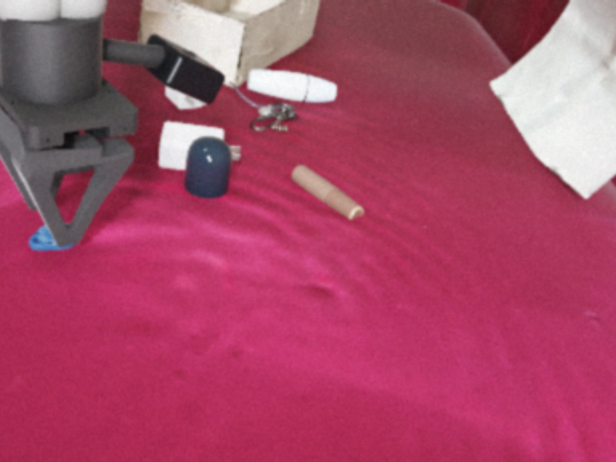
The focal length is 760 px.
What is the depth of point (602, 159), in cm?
67.9
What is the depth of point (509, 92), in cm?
87.0
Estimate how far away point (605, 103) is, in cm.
71.6
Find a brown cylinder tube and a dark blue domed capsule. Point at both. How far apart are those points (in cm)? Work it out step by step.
Brown cylinder tube: pixel (303, 175), depth ≈ 62.3 cm
Dark blue domed capsule: pixel (206, 156), depth ≈ 57.3 cm
Offset in the image plane ≈ 7.3 cm
Depth offset = 62.3 - 57.3 = 5.0 cm
Distance = √(offset in the image plane² + depth offset²) = √(7.3² + 5.0²) = 8.8 cm
